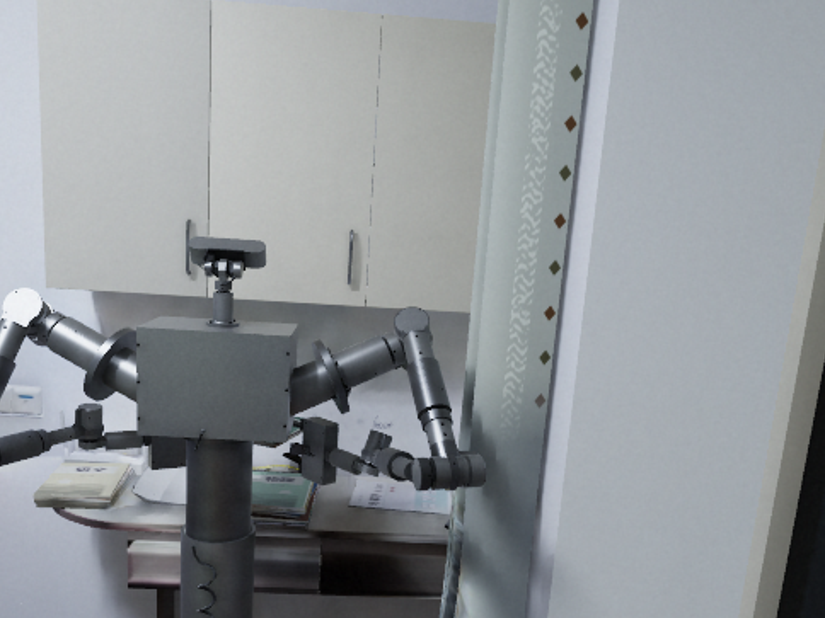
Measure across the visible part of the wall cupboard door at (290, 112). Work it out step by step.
True size: about 69.6 cm
Endpoints: (280, 301), (296, 6)
Size in the image = sqrt((296 - 280)^2 + (301 - 6)^2) = 295 px
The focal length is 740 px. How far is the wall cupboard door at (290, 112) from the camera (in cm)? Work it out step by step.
Depth = focal length * true size / size in the image = 740 * 69.6 / 295 = 174.6 cm
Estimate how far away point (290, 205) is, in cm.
182.7
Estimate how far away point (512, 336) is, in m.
1.511
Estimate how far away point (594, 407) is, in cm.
144.2
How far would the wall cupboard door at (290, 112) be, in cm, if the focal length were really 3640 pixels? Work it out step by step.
Depth = focal length * true size / size in the image = 3640 * 69.6 / 295 = 858.8 cm
